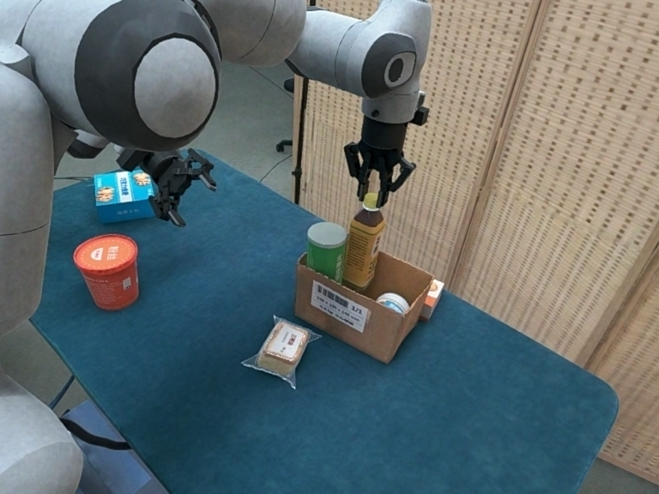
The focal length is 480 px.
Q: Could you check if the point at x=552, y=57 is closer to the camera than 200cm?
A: Yep.
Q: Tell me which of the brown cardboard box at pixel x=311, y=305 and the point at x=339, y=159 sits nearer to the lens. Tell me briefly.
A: the brown cardboard box at pixel x=311, y=305
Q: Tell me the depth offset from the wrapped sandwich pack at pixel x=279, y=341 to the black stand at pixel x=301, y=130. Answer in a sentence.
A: It's 102.3cm deeper.
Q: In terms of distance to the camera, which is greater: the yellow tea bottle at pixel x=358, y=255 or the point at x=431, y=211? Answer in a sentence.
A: The point at x=431, y=211, it's more distant.
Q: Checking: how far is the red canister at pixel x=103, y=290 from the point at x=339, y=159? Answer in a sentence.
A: The distance is about 137.0cm.
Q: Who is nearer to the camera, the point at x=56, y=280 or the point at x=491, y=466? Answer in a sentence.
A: The point at x=491, y=466 is in front.
